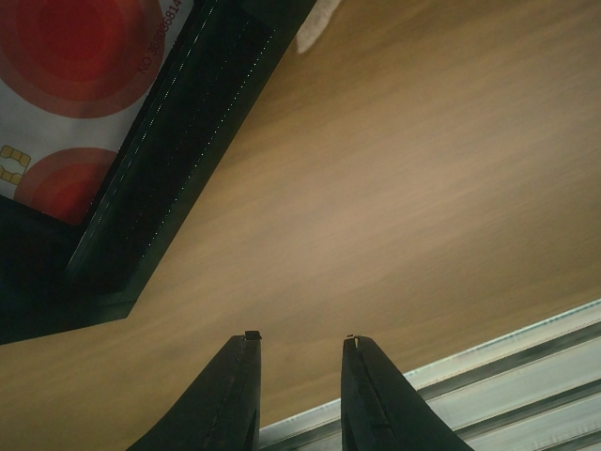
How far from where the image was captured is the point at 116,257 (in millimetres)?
155

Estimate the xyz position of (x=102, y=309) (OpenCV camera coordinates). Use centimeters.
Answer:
(-6.2, 2.6, 15.3)

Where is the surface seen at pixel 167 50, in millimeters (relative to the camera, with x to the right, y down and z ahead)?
(-40, -53, 148)

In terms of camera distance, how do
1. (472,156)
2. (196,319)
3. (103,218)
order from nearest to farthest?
1. (103,218)
2. (472,156)
3. (196,319)

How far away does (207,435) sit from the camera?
60 millimetres

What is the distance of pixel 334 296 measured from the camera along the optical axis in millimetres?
200

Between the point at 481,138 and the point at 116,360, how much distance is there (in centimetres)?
17.0

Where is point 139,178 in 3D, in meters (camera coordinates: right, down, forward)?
(-0.045, -0.013, 0.137)

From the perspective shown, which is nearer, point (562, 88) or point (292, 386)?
point (562, 88)

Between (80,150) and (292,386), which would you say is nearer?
(80,150)

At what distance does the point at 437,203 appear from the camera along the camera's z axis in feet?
0.612

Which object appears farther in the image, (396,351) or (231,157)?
(396,351)

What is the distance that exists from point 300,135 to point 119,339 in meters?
0.113

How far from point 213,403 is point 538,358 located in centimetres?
19.2

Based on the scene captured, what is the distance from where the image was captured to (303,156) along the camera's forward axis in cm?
17.7

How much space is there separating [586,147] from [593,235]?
0.036m

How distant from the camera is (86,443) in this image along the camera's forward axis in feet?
0.731

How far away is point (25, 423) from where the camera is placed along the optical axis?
217 mm

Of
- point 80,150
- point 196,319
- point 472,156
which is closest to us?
point 80,150

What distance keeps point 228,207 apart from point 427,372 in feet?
0.375

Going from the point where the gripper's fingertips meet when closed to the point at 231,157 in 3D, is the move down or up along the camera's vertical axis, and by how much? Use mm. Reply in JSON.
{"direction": "up", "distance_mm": 52}

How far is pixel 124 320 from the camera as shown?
199 millimetres

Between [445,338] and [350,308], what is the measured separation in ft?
0.143

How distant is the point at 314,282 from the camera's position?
7.74 inches

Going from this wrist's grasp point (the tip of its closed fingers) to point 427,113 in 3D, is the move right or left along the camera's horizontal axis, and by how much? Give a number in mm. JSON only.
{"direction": "right", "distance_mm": 44}

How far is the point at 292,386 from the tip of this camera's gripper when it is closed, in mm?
126

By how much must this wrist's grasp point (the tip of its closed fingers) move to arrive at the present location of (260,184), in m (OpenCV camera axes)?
(-0.015, -0.042, 0.083)
